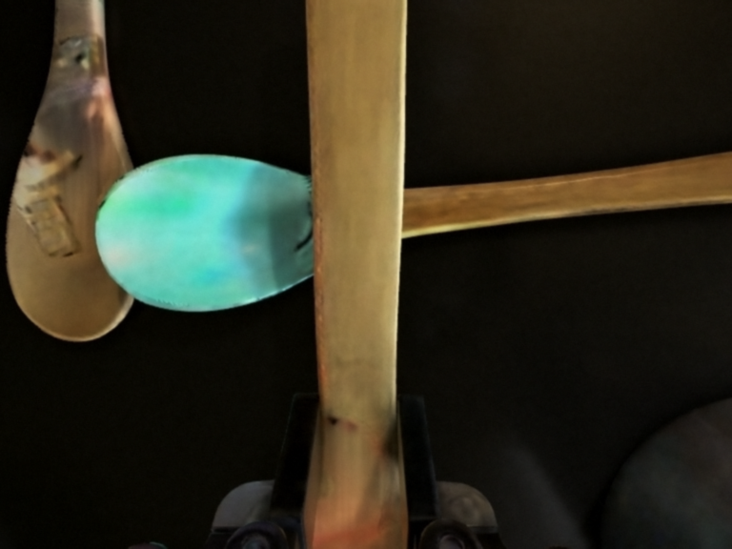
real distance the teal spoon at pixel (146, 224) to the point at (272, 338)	68 millimeters
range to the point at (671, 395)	170 millimeters
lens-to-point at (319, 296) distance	107 millimeters
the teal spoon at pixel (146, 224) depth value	148 millimeters
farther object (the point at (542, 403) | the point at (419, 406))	The point at (542, 403)
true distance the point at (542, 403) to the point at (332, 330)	116 millimeters
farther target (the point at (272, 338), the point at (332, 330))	The point at (272, 338)
